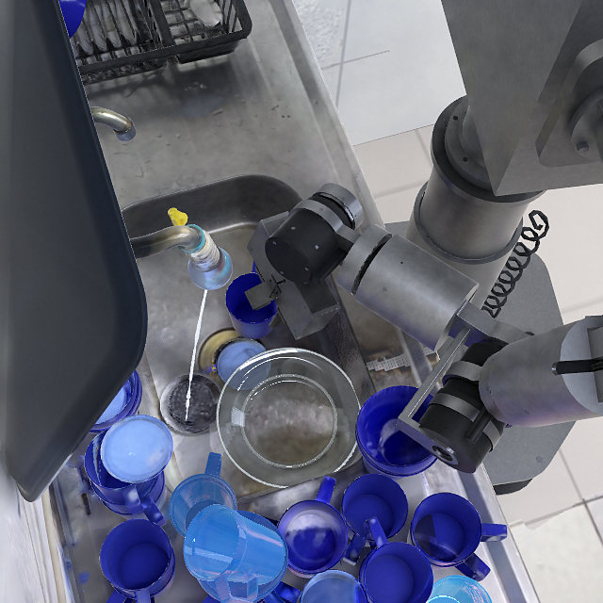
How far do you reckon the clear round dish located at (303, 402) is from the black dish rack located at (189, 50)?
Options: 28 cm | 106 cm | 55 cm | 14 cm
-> 55 cm
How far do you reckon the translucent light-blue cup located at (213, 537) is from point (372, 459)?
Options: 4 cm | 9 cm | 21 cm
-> 21 cm
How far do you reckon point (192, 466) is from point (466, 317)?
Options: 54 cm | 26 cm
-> 54 cm
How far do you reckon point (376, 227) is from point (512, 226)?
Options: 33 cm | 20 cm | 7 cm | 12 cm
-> 33 cm
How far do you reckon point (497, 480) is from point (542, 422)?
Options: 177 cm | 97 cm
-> 97 cm
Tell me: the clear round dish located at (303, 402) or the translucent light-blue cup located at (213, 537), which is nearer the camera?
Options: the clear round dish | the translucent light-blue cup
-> the translucent light-blue cup
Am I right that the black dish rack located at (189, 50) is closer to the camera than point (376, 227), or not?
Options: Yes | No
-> No
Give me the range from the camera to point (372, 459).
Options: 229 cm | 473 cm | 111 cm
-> 111 cm
